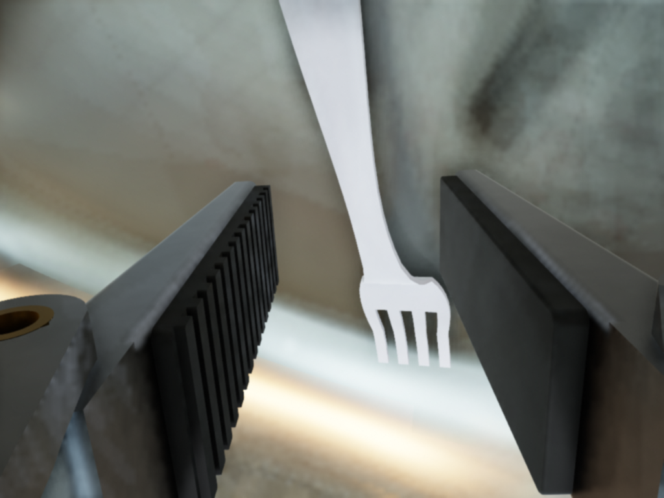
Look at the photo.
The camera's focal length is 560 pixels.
depth from camera for the white plastic fork @ x=349, y=139
A: 47mm
B: 102mm
C: 222mm
B: 102mm
I wonder if the spot at x=203, y=171 is further away from the camera than the spot at x=515, y=290.
A: Yes
B: No
A: Yes
What's the distance from my viewpoint to the spot at x=213, y=141?
A: 135mm
B: 273mm
C: 66mm
A: 135mm
